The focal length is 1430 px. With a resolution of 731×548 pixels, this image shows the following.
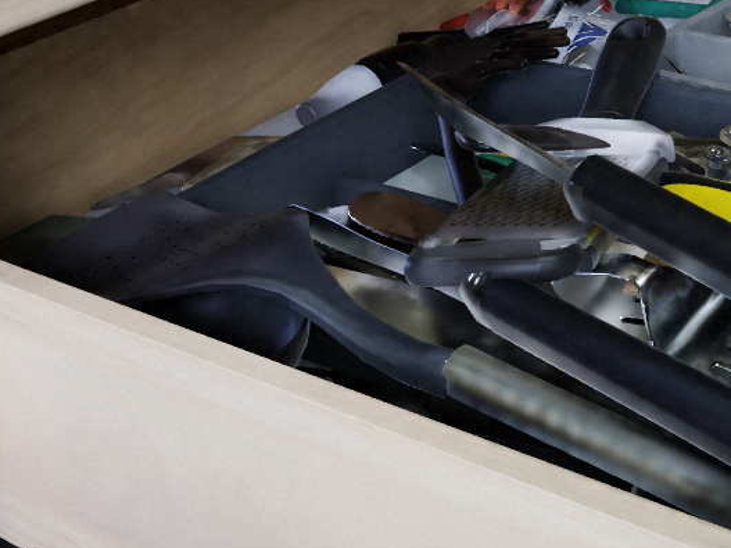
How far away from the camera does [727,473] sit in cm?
42.0

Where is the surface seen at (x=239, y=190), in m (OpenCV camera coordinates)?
(-0.056, -0.037, 0.634)

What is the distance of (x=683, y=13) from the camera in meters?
0.888

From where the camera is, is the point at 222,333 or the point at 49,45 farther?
the point at 49,45

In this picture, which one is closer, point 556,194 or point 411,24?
point 556,194

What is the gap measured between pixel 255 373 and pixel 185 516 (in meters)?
0.073

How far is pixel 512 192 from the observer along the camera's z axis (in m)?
0.573

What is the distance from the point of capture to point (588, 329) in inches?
18.12

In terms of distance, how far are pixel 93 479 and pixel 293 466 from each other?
10.0cm

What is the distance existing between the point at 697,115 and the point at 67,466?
0.350 metres

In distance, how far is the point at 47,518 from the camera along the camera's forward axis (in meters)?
0.499

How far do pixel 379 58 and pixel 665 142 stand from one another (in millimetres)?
220

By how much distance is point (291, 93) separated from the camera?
809mm

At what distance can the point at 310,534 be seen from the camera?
40.5 cm

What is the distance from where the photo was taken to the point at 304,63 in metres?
0.811

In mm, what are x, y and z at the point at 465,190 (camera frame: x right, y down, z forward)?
(42, -35, 602)

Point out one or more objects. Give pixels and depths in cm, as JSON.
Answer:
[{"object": "pierced turner", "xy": [165, 243], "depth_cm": 56.6}, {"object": "hand grater", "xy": [525, 199], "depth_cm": 56.0}, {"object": "black pasta server", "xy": [459, 72], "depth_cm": 69.5}]

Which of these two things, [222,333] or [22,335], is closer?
[22,335]
